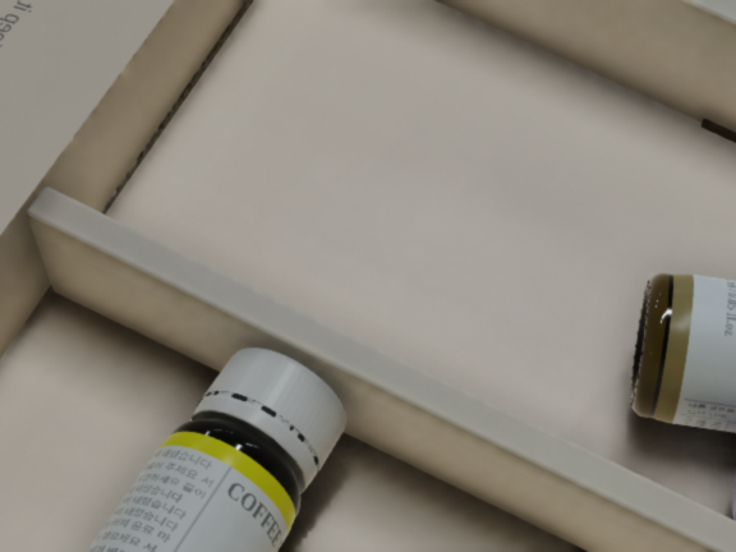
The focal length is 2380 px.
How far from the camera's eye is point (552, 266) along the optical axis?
0.406 m

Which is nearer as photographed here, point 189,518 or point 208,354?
point 189,518

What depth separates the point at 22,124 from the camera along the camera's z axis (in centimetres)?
38.6

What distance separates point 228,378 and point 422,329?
44mm

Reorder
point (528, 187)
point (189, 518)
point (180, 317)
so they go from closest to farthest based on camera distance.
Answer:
1. point (189, 518)
2. point (180, 317)
3. point (528, 187)

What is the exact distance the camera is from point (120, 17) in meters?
0.399

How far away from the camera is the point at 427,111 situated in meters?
0.423

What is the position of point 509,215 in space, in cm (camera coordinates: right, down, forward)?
(2.4, -1.1, 41.1)

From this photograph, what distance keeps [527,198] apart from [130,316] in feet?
0.239

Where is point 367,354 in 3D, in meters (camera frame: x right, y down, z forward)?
(0.000, 0.012, 0.367)

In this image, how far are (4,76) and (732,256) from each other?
0.417 feet

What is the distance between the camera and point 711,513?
354 mm

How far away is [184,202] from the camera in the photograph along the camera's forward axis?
1.348 feet

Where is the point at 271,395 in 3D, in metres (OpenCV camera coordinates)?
(-0.015, 0.018, 0.364)

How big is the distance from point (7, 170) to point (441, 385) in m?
0.079

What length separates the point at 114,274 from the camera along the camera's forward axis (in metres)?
0.380

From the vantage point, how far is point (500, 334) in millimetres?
398

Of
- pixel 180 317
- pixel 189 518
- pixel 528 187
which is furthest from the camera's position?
pixel 528 187

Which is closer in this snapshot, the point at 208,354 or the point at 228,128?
the point at 208,354

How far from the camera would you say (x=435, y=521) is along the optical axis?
0.379 metres

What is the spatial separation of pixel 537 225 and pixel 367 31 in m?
0.051

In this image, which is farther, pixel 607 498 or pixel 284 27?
pixel 284 27

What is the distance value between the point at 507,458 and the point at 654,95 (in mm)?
93
